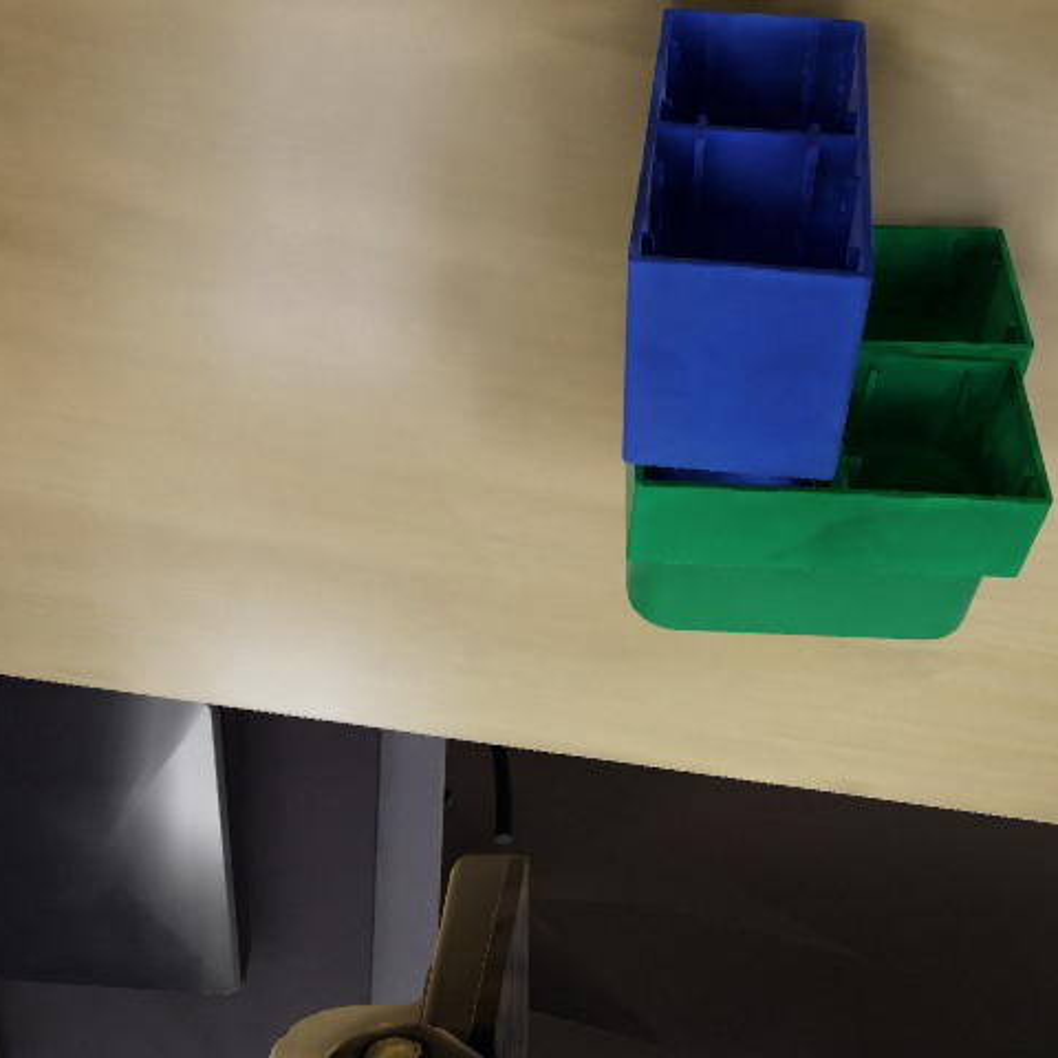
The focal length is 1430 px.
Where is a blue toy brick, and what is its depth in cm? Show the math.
Location: (759, 402)
Endpoints: (630, 242), (872, 256)
Span in the image = sqrt((872 - 630)^2 + (256 - 242)^2) = 242 px
Real span: about 3.1 cm
Depth = focal length * real span / span in the image = 1430 * 3.1 / 242 = 18.3 cm
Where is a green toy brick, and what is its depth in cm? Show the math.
Location: (951, 514)
Endpoints: (625, 494), (1051, 494)
Span in the image = 1051 - 625 = 426 px
Real span: about 6.5 cm
Depth = focal length * real span / span in the image = 1430 * 6.5 / 426 = 21.8 cm
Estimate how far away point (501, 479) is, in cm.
29.9
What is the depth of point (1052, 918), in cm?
194.9
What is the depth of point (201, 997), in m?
0.619
